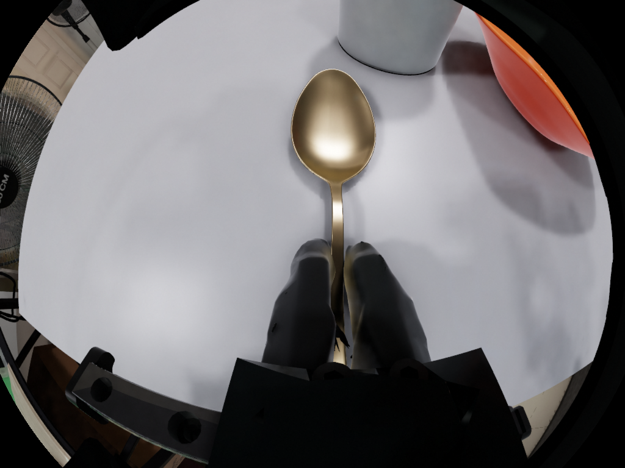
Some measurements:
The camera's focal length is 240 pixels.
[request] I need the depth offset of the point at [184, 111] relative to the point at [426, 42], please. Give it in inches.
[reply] 1.4 inches
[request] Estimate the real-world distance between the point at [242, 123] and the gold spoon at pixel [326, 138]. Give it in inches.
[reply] 2.1 inches
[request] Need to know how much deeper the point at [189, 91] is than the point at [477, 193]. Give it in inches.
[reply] 0.9 inches
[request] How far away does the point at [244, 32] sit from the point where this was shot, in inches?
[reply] 5.8 inches
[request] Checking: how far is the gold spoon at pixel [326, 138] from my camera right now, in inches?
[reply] 4.7 inches
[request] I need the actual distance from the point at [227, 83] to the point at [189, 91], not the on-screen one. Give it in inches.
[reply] 1.3 inches
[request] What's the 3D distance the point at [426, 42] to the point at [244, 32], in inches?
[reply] 5.9 inches
